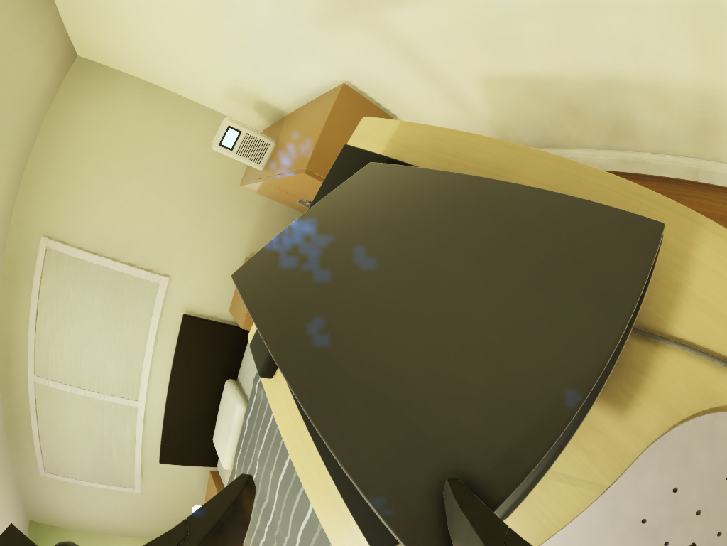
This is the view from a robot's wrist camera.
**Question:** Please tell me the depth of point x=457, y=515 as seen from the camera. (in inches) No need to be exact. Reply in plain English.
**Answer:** I'd estimate 3 inches.

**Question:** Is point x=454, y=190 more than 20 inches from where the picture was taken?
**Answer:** No.

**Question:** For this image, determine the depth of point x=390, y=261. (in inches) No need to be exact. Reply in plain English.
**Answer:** 9 inches.

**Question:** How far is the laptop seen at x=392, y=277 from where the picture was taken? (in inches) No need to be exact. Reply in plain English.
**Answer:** It's about 9 inches away.

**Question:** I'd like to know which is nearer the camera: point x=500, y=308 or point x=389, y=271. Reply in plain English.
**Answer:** Point x=500, y=308 is the nearer one.

